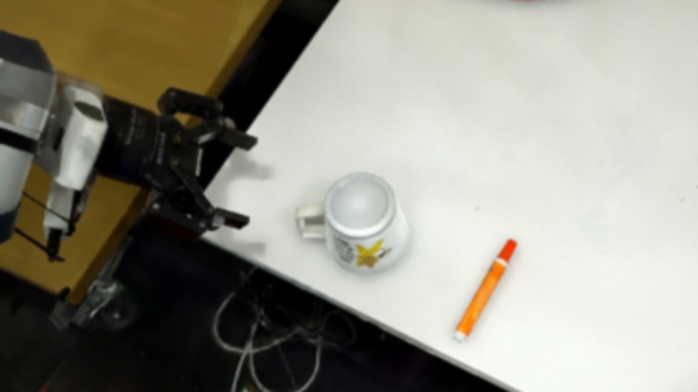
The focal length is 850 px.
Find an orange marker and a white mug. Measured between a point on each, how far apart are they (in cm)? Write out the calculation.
Orange marker: pixel (466, 324), depth ≈ 92.2 cm
White mug: pixel (365, 237), depth ≈ 89.4 cm
Difference in the image plane ≈ 14.2 cm
Depth difference = 92.2 - 89.4 = 2.8 cm
Distance = √(difference in the image plane² + depth difference²) = √(14.2² + 2.8²) = 14.5 cm
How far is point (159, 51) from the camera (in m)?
1.115
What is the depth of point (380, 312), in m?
0.949
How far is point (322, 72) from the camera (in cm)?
109.0
